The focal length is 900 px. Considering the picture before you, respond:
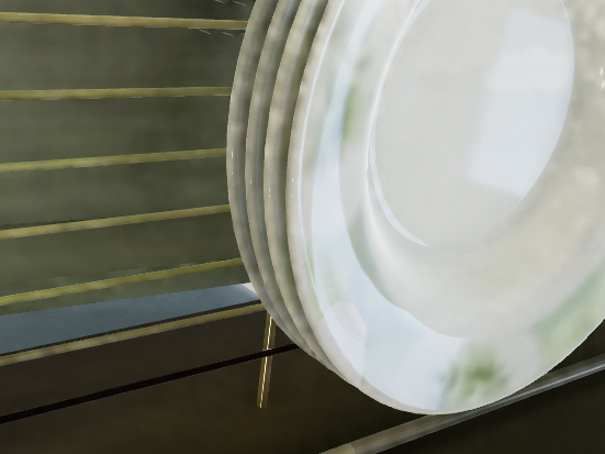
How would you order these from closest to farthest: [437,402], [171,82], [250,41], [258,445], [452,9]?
1. [250,41]
2. [452,9]
3. [437,402]
4. [258,445]
5. [171,82]

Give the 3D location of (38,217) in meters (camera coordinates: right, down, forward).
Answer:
(-0.095, -0.004, 0.331)

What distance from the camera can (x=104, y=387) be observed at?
348 mm

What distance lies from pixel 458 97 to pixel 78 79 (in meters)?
0.133

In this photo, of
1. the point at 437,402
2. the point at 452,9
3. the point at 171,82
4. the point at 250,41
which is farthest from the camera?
the point at 171,82

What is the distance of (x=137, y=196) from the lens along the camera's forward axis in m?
0.354

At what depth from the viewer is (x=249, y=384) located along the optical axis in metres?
0.362

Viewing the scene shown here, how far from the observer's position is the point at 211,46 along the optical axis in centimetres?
35.2

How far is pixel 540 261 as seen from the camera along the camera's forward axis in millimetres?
334

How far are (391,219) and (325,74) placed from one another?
8.5 cm

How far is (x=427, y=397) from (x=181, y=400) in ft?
0.328

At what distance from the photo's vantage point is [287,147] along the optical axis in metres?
0.237

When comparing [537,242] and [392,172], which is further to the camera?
[537,242]

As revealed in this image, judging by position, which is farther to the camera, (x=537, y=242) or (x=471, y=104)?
(x=537, y=242)

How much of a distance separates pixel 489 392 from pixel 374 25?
149 millimetres

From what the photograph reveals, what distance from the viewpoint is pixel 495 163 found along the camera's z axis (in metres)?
0.320

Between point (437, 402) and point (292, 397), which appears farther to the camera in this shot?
point (292, 397)

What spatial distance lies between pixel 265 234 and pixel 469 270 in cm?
10.0

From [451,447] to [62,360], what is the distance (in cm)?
15.7

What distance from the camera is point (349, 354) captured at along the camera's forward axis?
0.266 metres

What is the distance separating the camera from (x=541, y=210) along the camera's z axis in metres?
0.341

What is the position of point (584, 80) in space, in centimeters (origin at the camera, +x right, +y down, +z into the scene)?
(10.5, -5.5, 33.3)

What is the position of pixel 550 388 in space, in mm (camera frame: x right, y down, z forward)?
(104, 68, 375)
